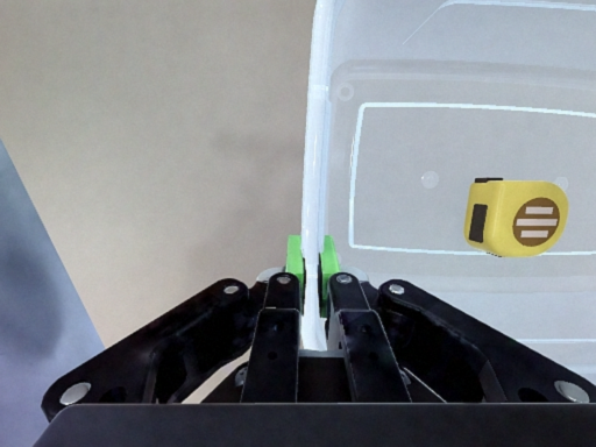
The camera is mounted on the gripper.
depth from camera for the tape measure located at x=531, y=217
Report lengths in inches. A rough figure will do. 8 inches.
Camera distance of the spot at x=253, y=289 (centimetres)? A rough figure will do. 11 centimetres.
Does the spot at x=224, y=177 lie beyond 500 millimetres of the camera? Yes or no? No.
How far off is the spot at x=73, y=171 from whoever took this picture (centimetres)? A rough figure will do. 22 centimetres.
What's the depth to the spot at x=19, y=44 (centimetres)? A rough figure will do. 20 centimetres.
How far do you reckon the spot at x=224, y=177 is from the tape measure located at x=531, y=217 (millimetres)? 227 millimetres.
